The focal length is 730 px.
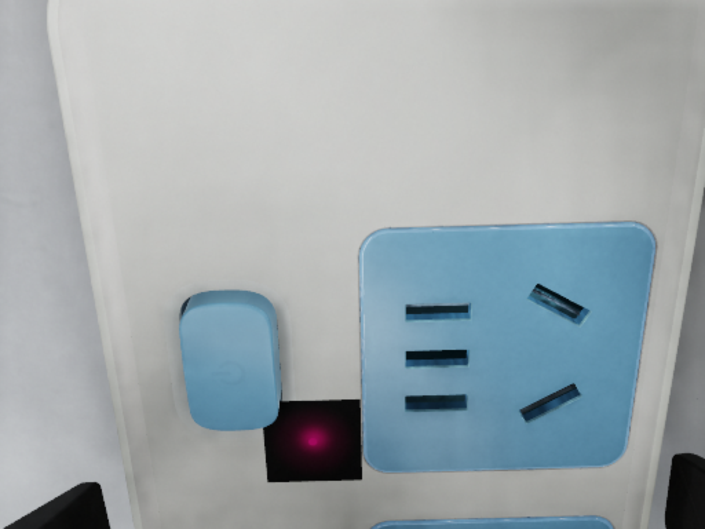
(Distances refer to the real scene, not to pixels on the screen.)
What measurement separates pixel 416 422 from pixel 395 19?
0.158 feet

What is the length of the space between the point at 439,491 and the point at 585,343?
2.8 centimetres

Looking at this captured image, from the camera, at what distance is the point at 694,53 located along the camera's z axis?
7.5 centimetres

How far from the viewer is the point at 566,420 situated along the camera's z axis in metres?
0.09

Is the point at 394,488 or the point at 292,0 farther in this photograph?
the point at 394,488

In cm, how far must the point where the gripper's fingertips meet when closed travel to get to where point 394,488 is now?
2.2

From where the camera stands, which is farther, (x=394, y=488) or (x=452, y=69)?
(x=394, y=488)

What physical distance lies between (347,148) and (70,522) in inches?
2.64

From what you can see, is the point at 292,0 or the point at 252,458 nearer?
the point at 292,0

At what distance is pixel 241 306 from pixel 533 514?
0.161 ft

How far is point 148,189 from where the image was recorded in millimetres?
80

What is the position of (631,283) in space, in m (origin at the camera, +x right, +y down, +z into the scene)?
(0.032, 0.002, 0.085)

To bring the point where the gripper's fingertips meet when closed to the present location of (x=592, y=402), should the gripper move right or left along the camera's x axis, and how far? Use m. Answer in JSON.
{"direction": "right", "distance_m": 0.025}

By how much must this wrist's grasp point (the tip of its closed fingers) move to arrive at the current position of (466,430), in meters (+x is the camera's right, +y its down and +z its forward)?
(0.009, -0.017, -0.024)

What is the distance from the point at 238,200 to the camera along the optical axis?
0.08 meters

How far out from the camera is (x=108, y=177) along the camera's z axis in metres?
0.08

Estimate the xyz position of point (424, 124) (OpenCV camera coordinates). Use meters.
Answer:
(0.008, -0.015, 0.078)

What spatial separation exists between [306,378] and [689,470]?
0.06m

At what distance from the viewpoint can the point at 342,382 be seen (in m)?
0.09

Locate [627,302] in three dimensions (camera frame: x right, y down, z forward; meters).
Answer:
(0.032, 0.004, 0.086)

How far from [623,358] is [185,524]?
61 millimetres

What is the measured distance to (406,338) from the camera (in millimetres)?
88

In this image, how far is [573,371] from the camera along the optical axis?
9.0 cm

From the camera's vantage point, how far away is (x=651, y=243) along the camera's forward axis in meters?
0.08
